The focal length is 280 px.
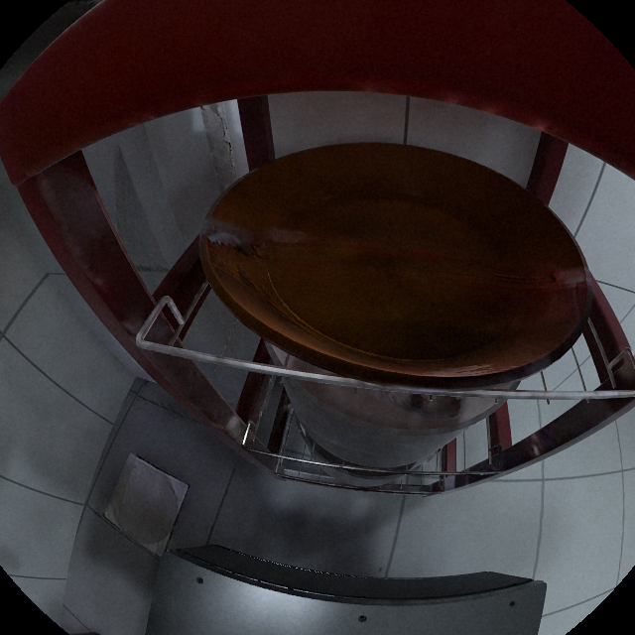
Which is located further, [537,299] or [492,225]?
[492,225]

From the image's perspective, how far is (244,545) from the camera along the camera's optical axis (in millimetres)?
522

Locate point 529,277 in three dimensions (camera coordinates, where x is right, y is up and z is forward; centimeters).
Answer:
(18.1, 3.4, 18.7)

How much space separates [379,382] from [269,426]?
0.73 meters

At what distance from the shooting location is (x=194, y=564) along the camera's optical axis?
0.22 meters

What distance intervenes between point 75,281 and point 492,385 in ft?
0.69

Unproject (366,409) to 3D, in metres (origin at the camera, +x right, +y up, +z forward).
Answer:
(0.072, -0.134, 0.385)

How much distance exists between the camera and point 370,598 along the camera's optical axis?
0.21 meters

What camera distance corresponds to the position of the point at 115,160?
9.61 inches

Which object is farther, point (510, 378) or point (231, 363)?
point (231, 363)

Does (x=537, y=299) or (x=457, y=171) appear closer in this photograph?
(x=537, y=299)

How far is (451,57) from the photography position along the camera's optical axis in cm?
3.1

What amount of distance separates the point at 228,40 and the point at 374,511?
78.6 centimetres

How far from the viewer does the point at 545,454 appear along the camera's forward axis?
0.21m

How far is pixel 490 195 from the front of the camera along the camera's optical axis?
0.24 metres

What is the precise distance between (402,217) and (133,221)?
35.6 centimetres

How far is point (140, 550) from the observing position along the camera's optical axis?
1.552 ft
